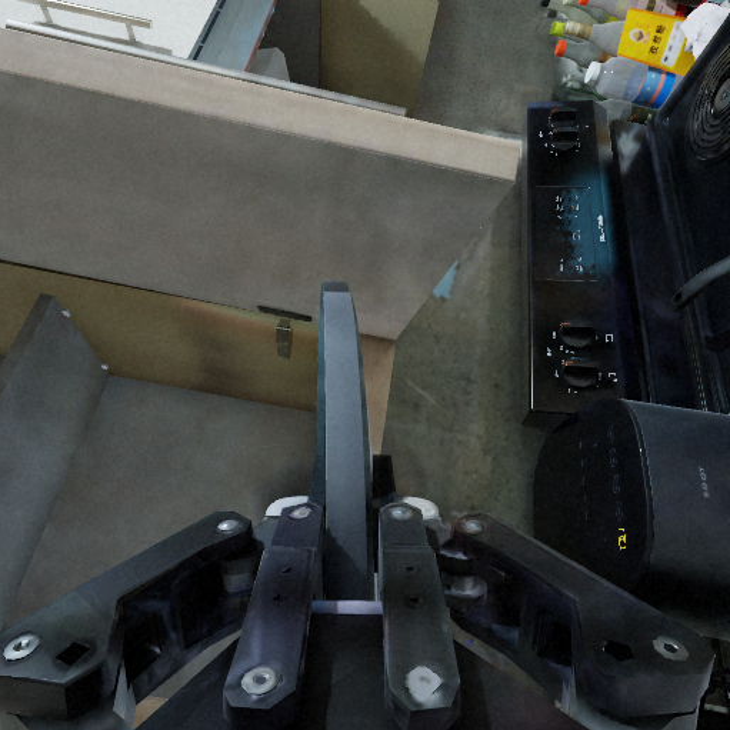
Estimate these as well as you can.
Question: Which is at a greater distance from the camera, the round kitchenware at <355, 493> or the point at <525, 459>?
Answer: I'd go with the point at <525, 459>.

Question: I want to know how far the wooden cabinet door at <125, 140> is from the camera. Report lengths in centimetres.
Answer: 24.8 centimetres or so.

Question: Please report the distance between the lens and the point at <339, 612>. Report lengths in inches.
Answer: Estimated at 4.1 inches.

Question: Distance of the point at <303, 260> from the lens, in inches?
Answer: Close to 14.9 inches.

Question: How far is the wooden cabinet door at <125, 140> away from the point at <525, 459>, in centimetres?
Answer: It's about 77.7 centimetres.

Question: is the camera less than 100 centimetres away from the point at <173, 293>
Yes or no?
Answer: yes

